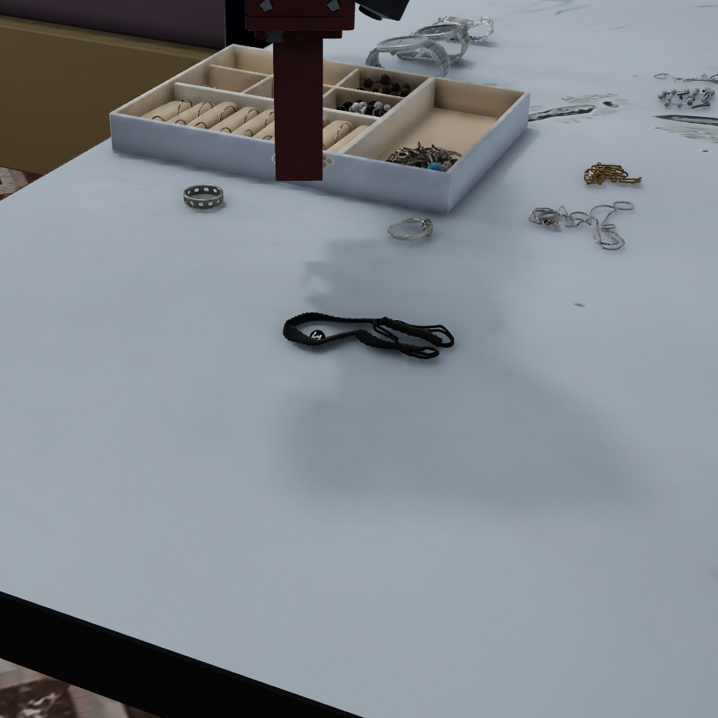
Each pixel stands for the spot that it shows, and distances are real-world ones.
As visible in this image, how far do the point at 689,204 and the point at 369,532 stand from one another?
1.160 ft

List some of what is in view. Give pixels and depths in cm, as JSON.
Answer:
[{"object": "gold long link chain", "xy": [617, 168], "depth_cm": 76.1}, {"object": "silver ring", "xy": [205, 206], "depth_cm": 71.0}, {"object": "silver watch", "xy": [436, 51], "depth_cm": 88.6}, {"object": "silver necklace", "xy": [550, 211], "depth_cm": 71.1}, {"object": "black hair tie", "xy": [371, 341], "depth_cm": 58.5}]

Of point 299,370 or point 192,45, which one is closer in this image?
point 299,370

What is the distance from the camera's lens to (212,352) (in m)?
0.580

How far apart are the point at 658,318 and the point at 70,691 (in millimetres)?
1011

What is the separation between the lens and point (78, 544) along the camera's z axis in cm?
46.2

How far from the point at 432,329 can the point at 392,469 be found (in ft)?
0.361

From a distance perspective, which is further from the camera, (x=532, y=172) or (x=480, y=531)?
(x=532, y=172)

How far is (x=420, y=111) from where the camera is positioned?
32.61 inches

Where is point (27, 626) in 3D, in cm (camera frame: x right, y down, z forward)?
(-11.2, 9.0, 43.8)

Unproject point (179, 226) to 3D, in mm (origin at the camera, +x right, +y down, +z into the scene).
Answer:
(-95, -70, 693)

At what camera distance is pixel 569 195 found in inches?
29.19

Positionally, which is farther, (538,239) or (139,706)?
(538,239)

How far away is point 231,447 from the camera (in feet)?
1.693

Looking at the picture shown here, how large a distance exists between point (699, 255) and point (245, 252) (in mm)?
236

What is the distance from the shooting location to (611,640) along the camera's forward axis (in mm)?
425

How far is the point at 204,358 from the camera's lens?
0.575 metres

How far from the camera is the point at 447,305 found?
62.3cm
